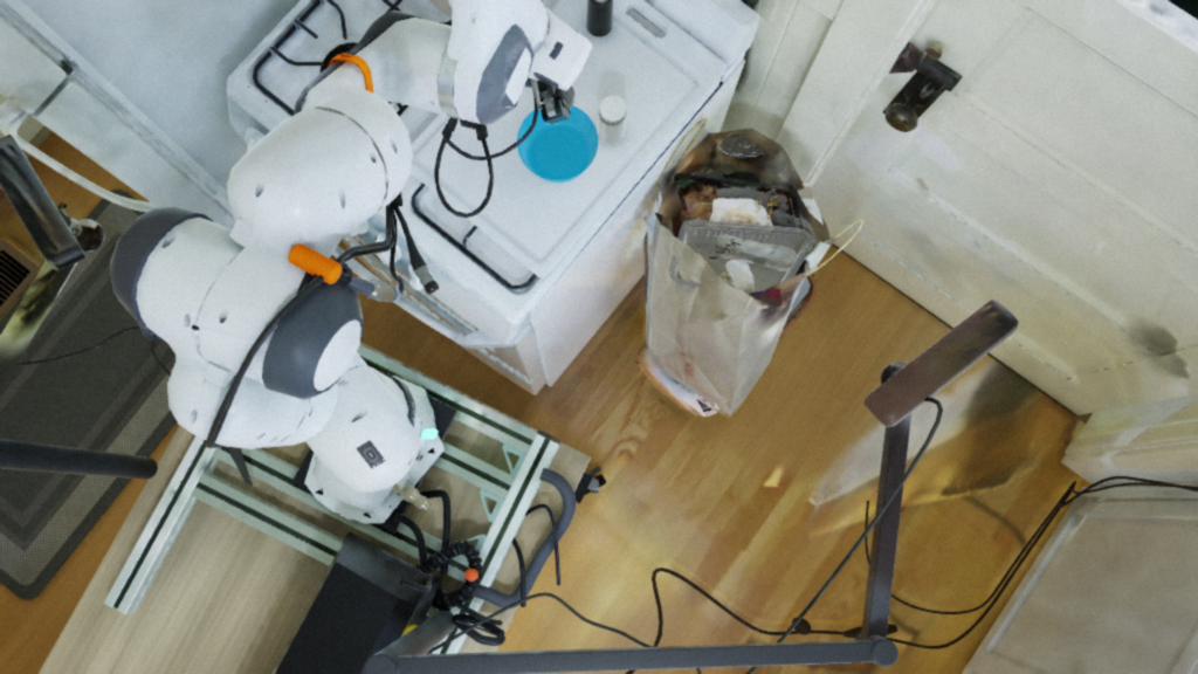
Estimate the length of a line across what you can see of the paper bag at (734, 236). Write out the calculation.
Physical span: about 43.7 cm
Edge pixels: (653, 357), (788, 158)
Span in pixels = sqrt((788 - 653)^2 + (357 - 158)^2) = 240 px
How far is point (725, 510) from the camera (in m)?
2.35
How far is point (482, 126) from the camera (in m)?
1.19
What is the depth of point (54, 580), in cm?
232.1
